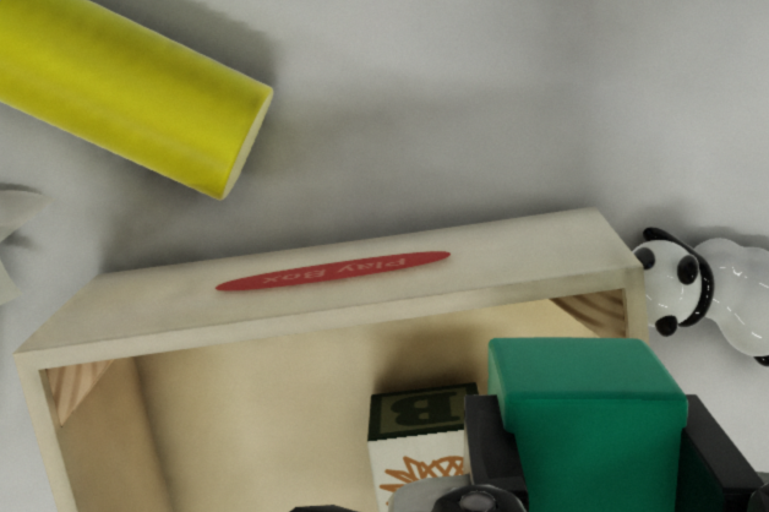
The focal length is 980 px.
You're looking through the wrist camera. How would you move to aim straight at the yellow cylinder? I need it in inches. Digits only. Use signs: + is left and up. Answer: [3.2, 2.0]
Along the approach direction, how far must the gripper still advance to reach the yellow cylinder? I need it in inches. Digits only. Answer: 2.8
